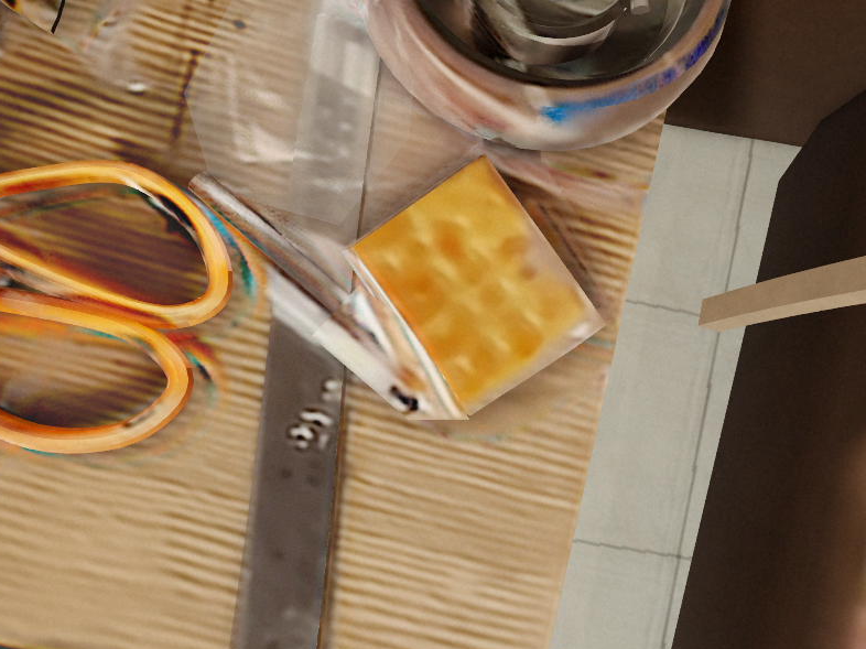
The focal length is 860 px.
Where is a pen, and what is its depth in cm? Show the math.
Location: (309, 271)
Endpoints: (194, 176), (341, 303)
Apparent span = sqrt((341 - 194)^2 + (303 - 176)^2) = 194 px
Actual span ≈ 6.5 cm
Depth = focal length * actual span / apparent span = 860 * 6.5 / 194 = 28.8 cm
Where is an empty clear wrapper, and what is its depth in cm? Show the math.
Location: (317, 75)
Endpoints: (214, 31), (409, 131)
Apparent span = sqrt((409 - 214)^2 + (131 - 31)^2) = 219 px
Actual span ≈ 7.9 cm
Depth = focal length * actual span / apparent span = 860 * 7.9 / 219 = 31.0 cm
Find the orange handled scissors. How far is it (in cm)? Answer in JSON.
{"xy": [125, 324], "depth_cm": 28.0}
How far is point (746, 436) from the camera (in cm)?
102.9
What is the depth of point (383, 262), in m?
0.29
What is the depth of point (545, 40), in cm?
30.8
